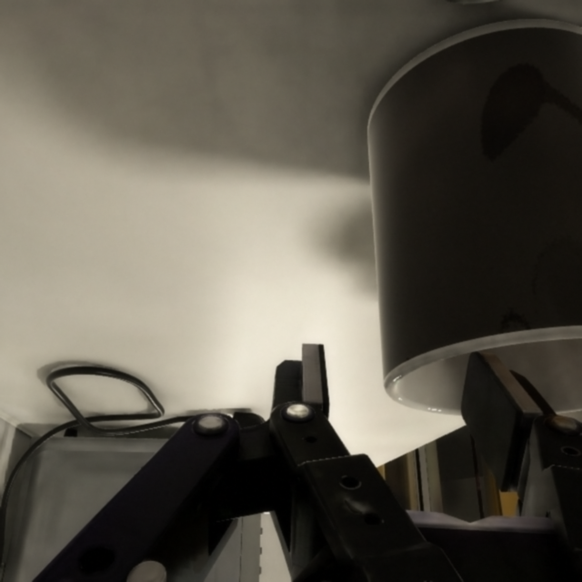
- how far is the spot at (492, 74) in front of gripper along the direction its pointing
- 18 mm
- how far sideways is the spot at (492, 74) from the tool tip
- Right 27 mm
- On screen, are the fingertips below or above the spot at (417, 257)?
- Below
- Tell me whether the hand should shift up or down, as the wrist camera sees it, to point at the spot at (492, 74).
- Up
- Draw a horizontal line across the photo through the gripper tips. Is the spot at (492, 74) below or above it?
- Above
